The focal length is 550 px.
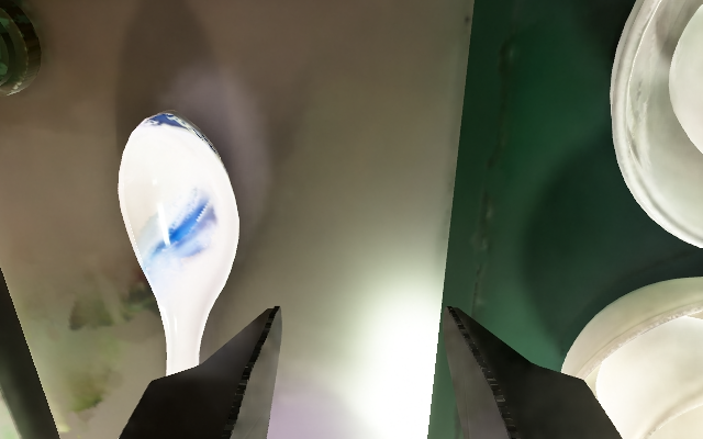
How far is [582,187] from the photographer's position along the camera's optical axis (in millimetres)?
216

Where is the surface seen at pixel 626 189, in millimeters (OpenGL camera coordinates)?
(107, 12, -216)

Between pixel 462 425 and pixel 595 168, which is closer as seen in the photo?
pixel 462 425

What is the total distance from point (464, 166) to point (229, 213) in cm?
9.5

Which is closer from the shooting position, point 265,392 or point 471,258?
point 265,392

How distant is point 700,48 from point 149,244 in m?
0.170

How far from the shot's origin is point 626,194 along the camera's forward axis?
0.712 feet

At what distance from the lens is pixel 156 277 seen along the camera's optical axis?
0.600ft

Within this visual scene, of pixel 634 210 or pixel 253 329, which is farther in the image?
pixel 634 210

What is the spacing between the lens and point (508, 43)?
19.1cm

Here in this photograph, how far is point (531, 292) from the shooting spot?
0.240 meters

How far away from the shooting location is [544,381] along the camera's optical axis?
0.073 metres

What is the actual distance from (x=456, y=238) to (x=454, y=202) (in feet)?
0.055

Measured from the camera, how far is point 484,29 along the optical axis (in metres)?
0.189

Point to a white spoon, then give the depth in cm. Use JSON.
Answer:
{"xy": [196, 212], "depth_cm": 17.2}

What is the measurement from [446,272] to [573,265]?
53 mm

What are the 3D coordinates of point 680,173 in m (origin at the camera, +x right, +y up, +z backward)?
(0.111, 0.015, -0.188)

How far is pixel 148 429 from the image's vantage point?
6.5 centimetres
